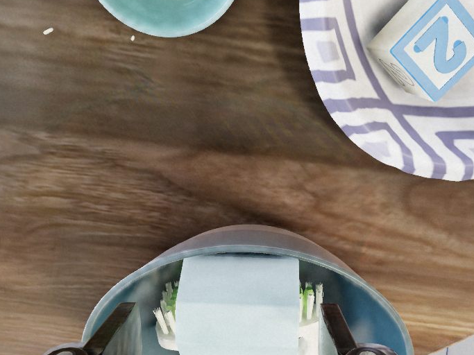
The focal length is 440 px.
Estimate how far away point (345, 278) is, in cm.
25.8
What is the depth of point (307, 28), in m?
0.168
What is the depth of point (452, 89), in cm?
21.3
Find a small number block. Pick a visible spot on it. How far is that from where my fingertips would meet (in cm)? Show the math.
Where the fingertips would meet: at (229, 323), depth ≈ 16.5 cm
Small number block: at (435, 30), depth ≈ 16.8 cm
Ahead = object depth − fingertip depth = 16.8 − 16.5 = 0.3 cm
Right of the fingertips ≈ 7.9 cm
Down from the fingertips ≈ -11.2 cm
Straight-line distance = √(ahead² + right² + down²) = √(0.3² + 7.9² + (-11.2)²) = 13.7 cm
